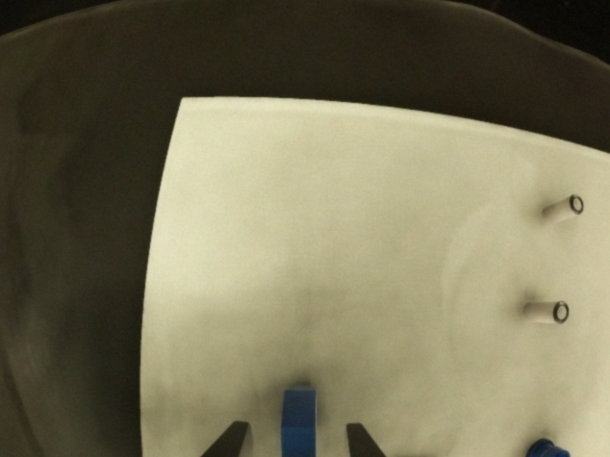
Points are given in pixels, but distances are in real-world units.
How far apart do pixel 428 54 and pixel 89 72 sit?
0.170m

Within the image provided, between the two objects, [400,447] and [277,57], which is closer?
[400,447]

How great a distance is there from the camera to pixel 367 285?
0.348 feet

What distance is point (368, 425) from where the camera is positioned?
97 millimetres

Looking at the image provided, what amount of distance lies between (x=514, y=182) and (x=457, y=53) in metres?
0.067

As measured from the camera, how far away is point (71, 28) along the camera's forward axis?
0.142 m

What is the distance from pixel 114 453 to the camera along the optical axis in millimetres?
100

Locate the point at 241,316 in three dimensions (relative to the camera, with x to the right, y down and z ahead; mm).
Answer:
(-21, 29, 105)

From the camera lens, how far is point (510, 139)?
0.115 metres

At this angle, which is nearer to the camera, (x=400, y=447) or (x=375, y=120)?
(x=400, y=447)

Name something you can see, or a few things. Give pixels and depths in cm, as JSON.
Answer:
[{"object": "small blue block", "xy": [298, 431], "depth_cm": 7.3}]

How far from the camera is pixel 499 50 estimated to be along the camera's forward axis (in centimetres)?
12.6

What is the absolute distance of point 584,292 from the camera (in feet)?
0.334

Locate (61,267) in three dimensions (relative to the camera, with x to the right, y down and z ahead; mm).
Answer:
(-107, 18, 116)

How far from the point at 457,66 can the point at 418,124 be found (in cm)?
4.4

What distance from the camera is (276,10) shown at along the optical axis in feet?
0.437
